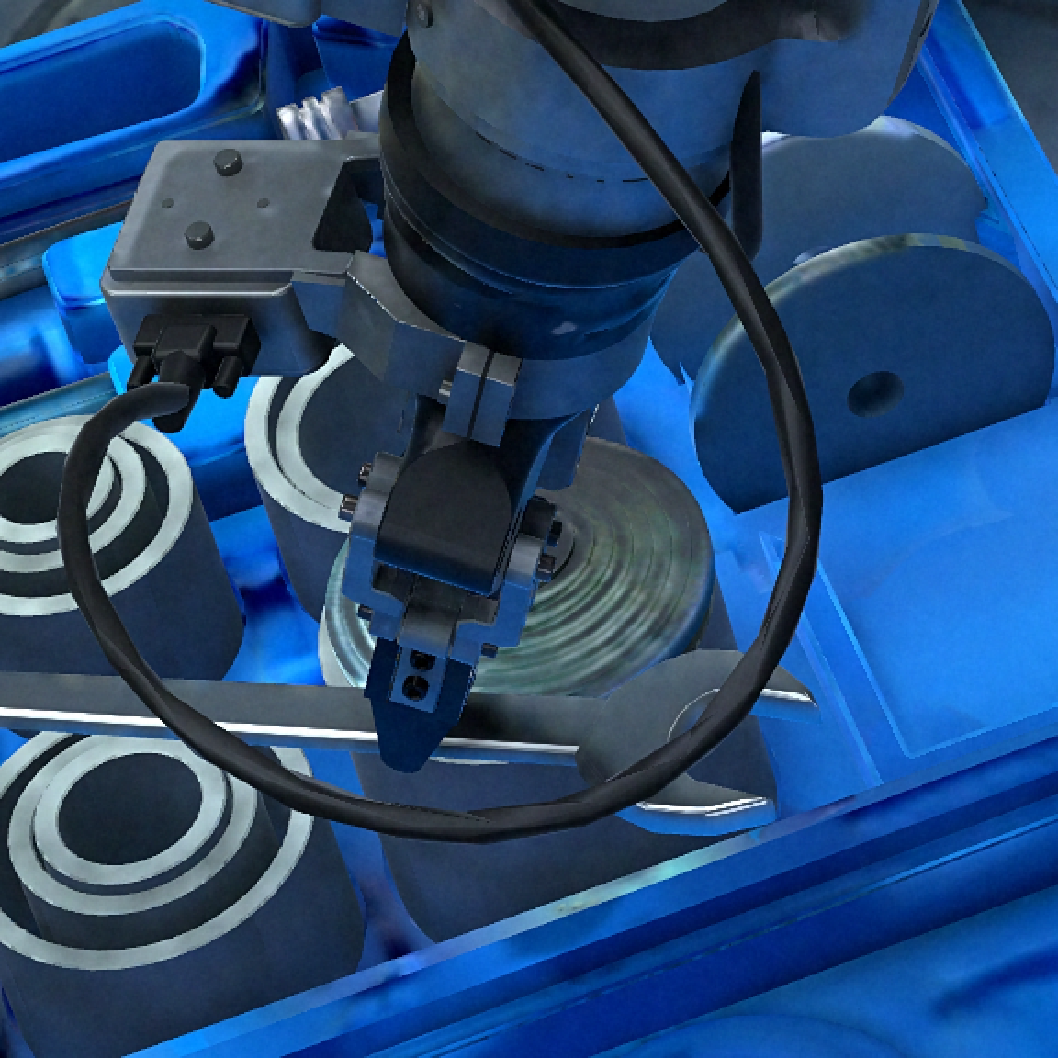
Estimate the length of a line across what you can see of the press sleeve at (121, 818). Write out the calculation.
Physical size ≈ 4.3 cm
Endpoints: (40, 851), (224, 777)
Size in pixels = sqrt((224 - 40)^2 + (851 - 777)^2) = 198 px
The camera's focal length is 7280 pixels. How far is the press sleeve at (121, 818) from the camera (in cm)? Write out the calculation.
Distance from the camera = focal length * physical size / size in pixels = 7280 * 4.3 / 198 = 158.1 cm
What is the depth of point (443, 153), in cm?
134.3
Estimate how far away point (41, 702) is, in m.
1.53
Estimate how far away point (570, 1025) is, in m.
1.58
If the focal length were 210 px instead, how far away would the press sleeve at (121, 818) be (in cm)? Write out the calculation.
Distance from the camera = focal length * physical size / size in pixels = 210 * 4.3 / 198 = 4.6 cm
